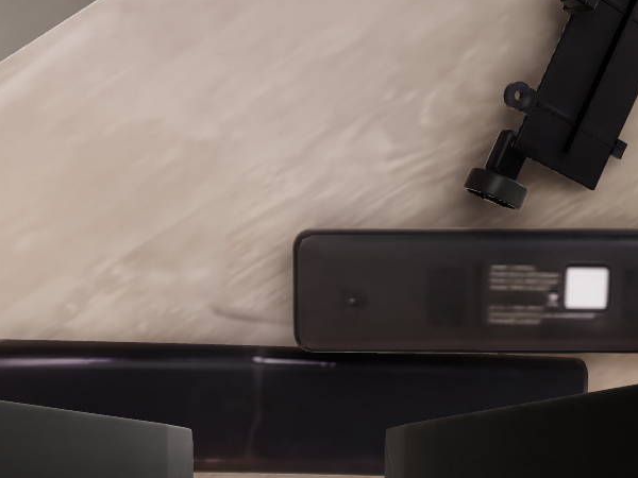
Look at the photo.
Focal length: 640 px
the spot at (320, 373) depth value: 179 millimetres
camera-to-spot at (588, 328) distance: 172 millimetres
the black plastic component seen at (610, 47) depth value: 172 millimetres
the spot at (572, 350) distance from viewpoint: 173 millimetres
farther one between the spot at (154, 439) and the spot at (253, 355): The spot at (253, 355)
